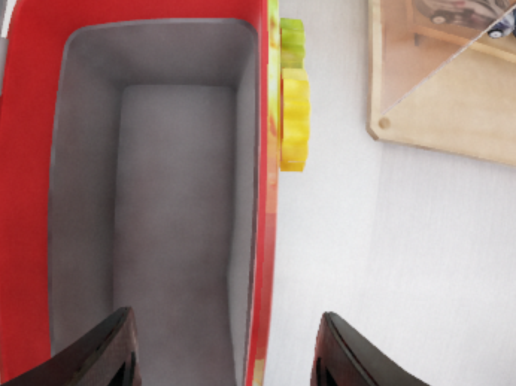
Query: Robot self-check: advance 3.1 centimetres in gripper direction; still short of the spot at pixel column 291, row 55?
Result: yes
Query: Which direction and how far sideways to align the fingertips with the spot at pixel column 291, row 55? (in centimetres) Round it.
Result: 2 centimetres right
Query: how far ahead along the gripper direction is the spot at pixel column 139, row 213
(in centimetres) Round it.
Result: around 13 centimetres
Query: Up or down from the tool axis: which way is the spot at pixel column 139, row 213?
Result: down
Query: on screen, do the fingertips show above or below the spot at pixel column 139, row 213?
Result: below
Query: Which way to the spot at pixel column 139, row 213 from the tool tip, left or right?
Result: left
